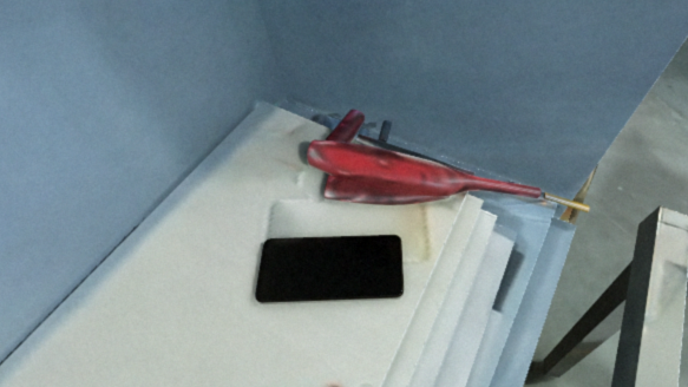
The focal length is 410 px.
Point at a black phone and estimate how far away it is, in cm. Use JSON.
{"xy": [296, 261], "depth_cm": 41.6}
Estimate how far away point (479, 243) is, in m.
0.473
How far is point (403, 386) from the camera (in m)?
0.374
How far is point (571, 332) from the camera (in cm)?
83.9
